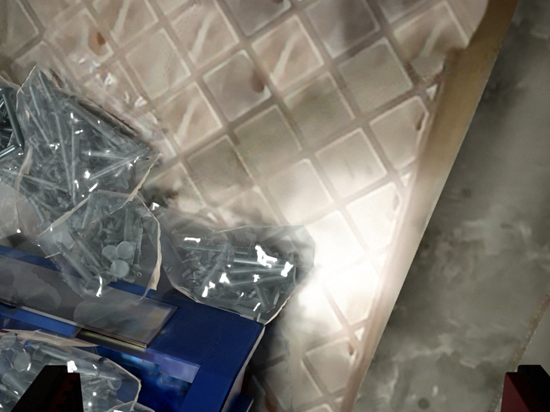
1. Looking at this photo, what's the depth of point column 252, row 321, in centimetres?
Estimated at 25.5 cm.
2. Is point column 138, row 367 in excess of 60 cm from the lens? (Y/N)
N
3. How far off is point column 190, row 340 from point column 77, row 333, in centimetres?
About 3.9 cm.
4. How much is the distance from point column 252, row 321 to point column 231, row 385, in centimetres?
Around 3.7 cm.
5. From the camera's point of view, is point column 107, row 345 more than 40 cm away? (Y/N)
N
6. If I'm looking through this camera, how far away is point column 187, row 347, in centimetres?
Close to 23.3 cm.
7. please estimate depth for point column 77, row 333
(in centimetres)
23.4 cm.
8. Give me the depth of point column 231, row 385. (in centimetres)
Maybe 22.1 cm.
